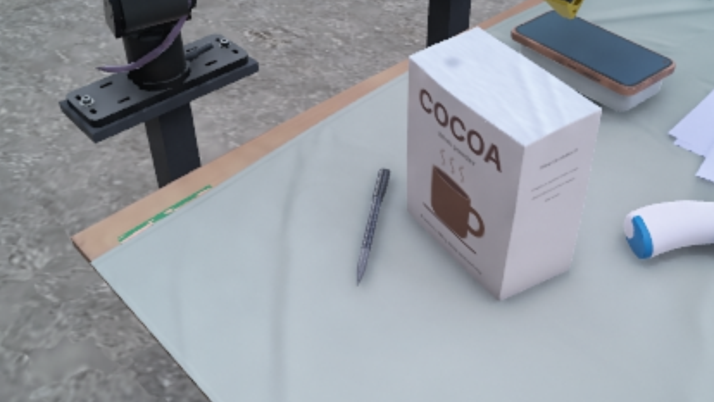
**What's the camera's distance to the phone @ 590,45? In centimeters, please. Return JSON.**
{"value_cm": 90.0}

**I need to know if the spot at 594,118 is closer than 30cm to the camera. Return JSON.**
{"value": false}

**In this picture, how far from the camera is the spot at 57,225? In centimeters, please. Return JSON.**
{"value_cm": 153.1}

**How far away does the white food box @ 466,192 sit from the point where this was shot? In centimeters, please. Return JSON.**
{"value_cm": 65.1}

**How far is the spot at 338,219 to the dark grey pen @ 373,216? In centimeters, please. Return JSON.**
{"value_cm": 3.4}

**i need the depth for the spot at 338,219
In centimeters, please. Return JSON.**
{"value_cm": 75.7}

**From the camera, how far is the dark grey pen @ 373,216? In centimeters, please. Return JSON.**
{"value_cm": 74.5}

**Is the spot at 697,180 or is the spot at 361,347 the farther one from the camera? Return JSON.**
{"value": "spot at 697,180"}

